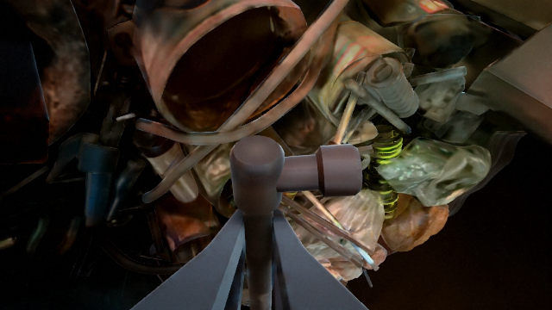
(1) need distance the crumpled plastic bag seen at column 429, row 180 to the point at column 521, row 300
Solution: 53.5 centimeters.
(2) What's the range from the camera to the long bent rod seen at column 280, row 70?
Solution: 34.2 centimeters.
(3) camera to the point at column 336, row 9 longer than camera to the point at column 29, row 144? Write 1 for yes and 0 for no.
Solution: 1
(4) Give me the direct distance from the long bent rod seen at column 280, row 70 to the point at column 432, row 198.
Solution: 33.3 centimeters.
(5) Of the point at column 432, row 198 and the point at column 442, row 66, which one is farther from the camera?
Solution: The point at column 432, row 198.
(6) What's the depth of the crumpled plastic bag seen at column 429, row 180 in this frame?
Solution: 45.9 centimeters.
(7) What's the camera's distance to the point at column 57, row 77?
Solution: 29.8 centimeters.
